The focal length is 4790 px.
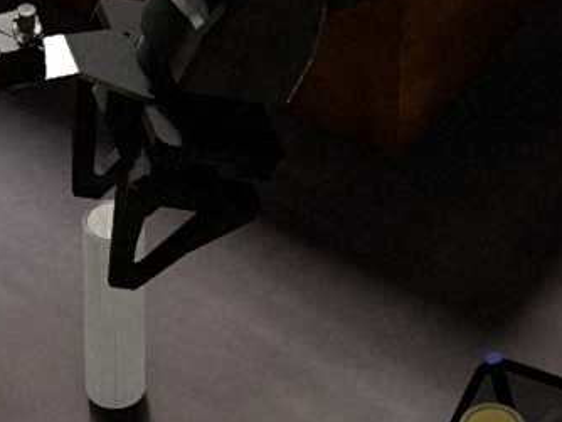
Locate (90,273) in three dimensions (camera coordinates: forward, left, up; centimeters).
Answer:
(220.8, 8.8, -2.9)

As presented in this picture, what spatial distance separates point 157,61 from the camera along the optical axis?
212.2cm

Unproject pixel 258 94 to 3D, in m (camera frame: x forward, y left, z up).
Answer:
(2.115, 0.010, 0.051)

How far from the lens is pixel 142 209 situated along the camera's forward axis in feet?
6.966

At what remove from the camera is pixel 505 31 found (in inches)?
96.33

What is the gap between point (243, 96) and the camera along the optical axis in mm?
2113

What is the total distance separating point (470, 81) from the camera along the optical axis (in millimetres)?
2431

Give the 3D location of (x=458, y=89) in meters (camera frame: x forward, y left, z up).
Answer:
(2.421, -0.090, 0.061)

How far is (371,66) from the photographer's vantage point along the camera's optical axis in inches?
92.63

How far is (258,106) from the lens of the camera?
2.153m

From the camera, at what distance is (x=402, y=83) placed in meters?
2.352

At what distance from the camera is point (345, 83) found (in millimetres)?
2371
